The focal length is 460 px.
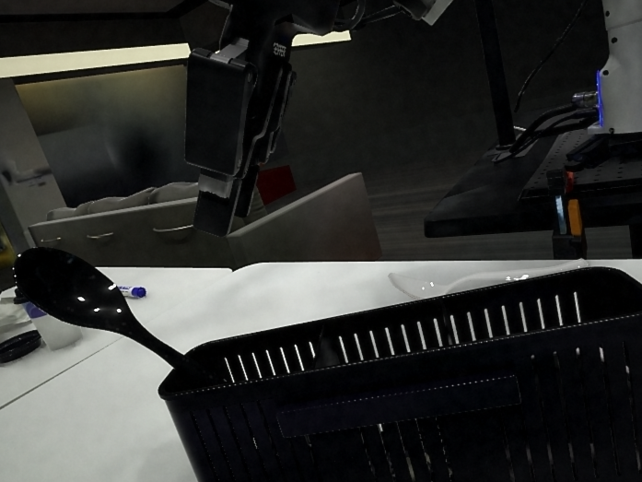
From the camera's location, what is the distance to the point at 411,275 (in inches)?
24.01

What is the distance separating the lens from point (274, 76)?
9.88 inches

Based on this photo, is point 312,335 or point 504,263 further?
point 504,263

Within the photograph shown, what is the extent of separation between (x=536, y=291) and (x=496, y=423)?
0.266ft

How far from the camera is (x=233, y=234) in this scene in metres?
1.774

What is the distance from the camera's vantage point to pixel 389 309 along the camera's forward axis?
0.285 metres

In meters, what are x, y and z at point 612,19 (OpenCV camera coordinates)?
(0.386, -0.293, 0.617)

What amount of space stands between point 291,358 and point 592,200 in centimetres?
47.3

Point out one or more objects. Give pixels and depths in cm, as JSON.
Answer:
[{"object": "black open box", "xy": [412, 392], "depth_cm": 22.6}, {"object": "black spoon", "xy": [40, 281], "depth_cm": 28.2}, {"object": "black cup lid", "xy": [10, 348], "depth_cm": 77.2}, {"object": "clear spoon", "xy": [422, 289], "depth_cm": 54.7}]

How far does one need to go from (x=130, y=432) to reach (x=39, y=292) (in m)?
0.222

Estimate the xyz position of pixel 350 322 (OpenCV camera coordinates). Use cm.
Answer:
(1.8, 5.1, 29.1)

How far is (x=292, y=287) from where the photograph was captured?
27.14 inches

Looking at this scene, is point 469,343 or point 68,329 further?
point 68,329

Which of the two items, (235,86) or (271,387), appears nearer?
(235,86)

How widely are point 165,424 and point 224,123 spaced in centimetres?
32.9

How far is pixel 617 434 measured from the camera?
8.93 inches

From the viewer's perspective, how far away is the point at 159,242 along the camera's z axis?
213.3 centimetres

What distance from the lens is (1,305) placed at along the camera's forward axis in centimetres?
94.1
